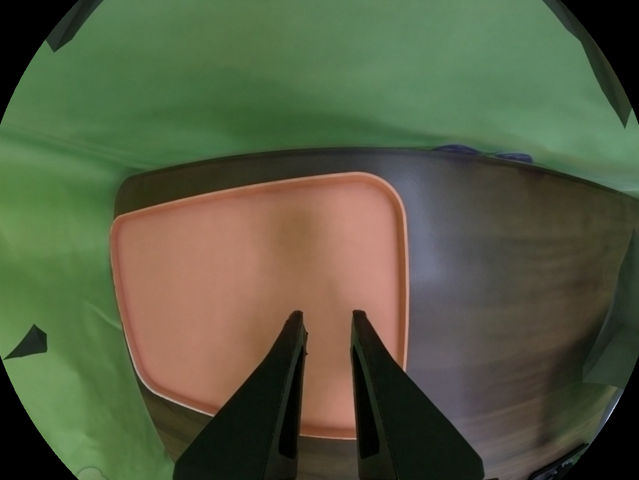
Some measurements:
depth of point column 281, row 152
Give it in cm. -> It's about 20.5cm away.
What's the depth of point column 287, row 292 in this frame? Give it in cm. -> The depth is 16.9cm.
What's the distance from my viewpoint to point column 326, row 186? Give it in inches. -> 6.2in or so.
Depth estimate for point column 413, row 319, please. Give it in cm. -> Approximately 18.9cm.
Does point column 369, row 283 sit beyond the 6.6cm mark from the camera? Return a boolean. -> true
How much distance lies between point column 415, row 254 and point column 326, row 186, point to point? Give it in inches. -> Somewhere around 3.8in.
